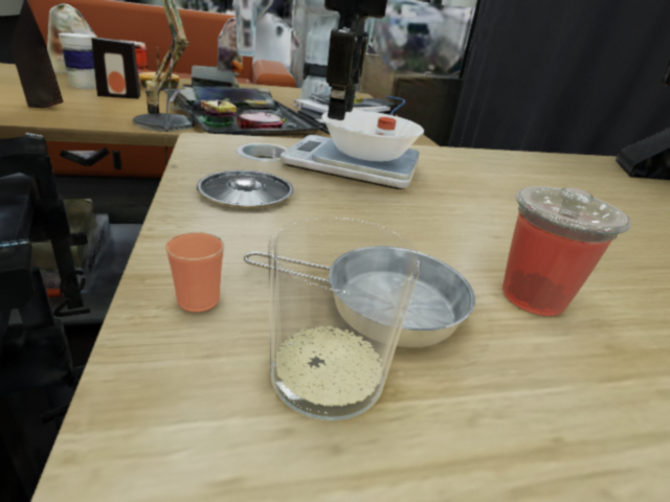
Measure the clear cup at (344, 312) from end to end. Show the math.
Actual size ≈ 12.5 cm
Endpoints: (344, 216), (344, 419)
Size in the image = 419 - 216 = 203 px
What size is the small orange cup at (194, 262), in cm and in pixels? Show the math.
Actual size ≈ 6.2 cm
Endpoints: (194, 232), (194, 311)
Size in the image = 311 - 232 = 79 px
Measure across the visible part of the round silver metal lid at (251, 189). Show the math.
Actual size ≈ 11.9 cm
Endpoints: (196, 189), (292, 189)
Size in the image = 292 - 196 = 96 px
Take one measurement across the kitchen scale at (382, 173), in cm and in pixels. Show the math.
Actual size ≈ 20.3 cm
Endpoints: (282, 151), (414, 170)
Size in the image = sqrt((414 - 282)^2 + (170 - 151)^2) = 133 px
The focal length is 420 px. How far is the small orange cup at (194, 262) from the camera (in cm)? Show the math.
Depth = focal length * actual size / size in the image = 420 * 6.2 / 79 = 33.0 cm
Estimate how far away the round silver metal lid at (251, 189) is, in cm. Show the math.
Depth = focal length * actual size / size in the image = 420 * 11.9 / 96 = 52.1 cm
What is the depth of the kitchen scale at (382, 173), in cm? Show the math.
Depth = focal length * actual size / size in the image = 420 * 20.3 / 133 = 64.1 cm
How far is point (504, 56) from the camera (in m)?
1.97
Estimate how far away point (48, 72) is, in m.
1.04
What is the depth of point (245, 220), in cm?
47.7
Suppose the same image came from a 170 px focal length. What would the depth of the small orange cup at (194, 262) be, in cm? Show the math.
Depth = focal length * actual size / size in the image = 170 * 6.2 / 79 = 13.3 cm
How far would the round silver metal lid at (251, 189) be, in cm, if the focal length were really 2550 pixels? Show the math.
Depth = focal length * actual size / size in the image = 2550 * 11.9 / 96 = 316.1 cm
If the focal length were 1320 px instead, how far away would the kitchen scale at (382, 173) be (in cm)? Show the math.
Depth = focal length * actual size / size in the image = 1320 * 20.3 / 133 = 201.5 cm
